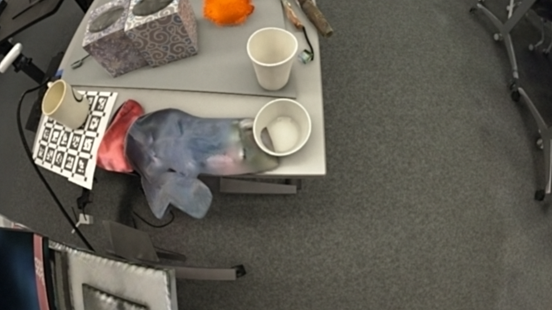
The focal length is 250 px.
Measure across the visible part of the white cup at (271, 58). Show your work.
Actual span: about 7.4 cm
Edges: (247, 51), (291, 64)
Span in the image = sqrt((291 - 247)^2 + (64 - 51)^2) = 46 px
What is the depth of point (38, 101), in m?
0.579
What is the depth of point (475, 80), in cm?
135.9
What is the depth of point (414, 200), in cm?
108.7
